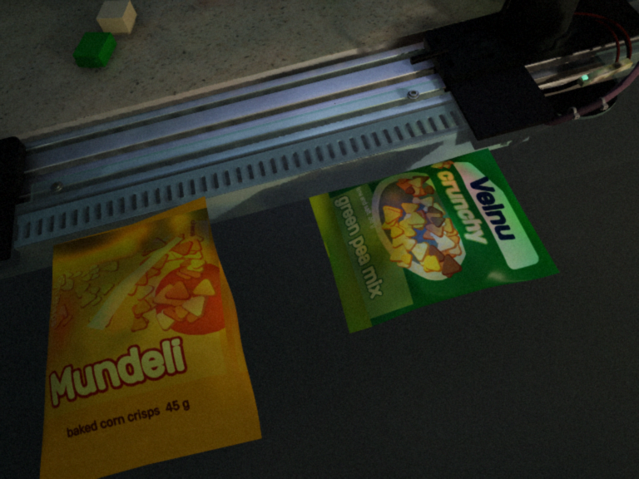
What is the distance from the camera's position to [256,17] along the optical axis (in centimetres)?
53.9

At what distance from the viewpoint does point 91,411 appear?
12.57 inches

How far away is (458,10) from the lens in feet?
1.675

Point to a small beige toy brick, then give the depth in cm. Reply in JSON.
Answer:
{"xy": [121, 12], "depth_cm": 52.9}

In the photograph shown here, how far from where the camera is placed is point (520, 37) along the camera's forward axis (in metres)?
0.441

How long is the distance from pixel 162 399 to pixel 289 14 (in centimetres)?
43.1

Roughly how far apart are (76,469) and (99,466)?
1.5 centimetres

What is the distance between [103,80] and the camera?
0.514 metres

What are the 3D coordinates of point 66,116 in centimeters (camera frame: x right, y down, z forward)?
(-26.4, -12.8, 49.1)

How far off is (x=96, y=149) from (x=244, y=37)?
0.661ft

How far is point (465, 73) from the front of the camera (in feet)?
1.450

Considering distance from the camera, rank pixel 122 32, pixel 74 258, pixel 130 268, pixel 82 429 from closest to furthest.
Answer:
pixel 82 429 → pixel 130 268 → pixel 74 258 → pixel 122 32

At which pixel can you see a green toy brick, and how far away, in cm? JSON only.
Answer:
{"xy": [96, 44], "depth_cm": 51.9}

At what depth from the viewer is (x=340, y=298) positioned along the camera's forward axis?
0.354m

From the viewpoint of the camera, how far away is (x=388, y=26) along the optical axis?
0.509m

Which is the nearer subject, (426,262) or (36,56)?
(426,262)

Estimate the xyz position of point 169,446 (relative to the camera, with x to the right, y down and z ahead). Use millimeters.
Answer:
(-100, 138, 314)

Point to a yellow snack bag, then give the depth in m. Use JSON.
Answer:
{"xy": [141, 321], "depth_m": 0.331}

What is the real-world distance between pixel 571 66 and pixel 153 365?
45.9 centimetres

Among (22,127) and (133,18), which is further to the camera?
(133,18)
